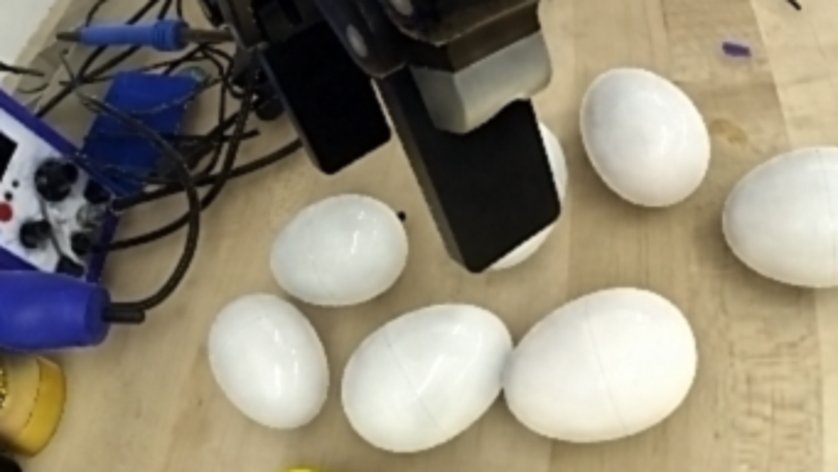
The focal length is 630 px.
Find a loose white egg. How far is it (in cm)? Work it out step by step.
Position in the image: (436, 345)
Edges: (346, 417), (510, 335)
Size in the image = √((510 − 346)² + (417 − 335)²) = 183 px
Physical size ≈ 6.1 cm
Depth = focal length × physical size / size in the image = 630 × 6.1 / 183 = 21.0 cm
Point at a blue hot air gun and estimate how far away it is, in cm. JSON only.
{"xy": [62, 320], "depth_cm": 27.7}
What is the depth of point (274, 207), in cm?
33.1
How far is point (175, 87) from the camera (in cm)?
40.4
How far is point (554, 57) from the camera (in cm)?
27.9
